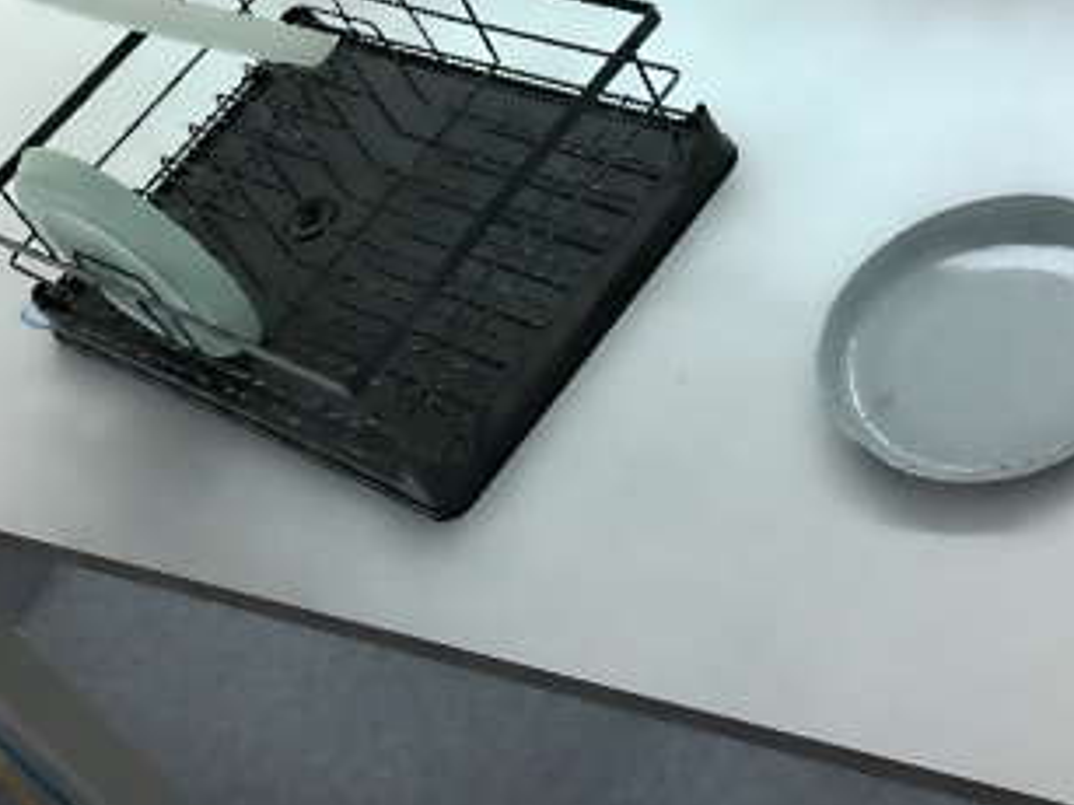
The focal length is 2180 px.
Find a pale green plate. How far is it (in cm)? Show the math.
Location: (92, 197)
Edge pixels: (15, 175), (258, 321)
Size in the image = √((258 − 15)² + (321 − 175)²) = 283 px
Real size ≈ 17.1 cm
Distance from the camera = focal length × real size ÷ size in the image = 2180 × 17.1 ÷ 283 = 131.7 cm
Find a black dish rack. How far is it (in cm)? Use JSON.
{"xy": [550, 145], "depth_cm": 121.4}
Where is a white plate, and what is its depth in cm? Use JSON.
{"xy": [166, 22], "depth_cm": 112.0}
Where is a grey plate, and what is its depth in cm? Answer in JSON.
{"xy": [1026, 351], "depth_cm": 112.4}
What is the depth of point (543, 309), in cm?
128.7
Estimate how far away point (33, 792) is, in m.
2.25
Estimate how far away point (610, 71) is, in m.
1.23
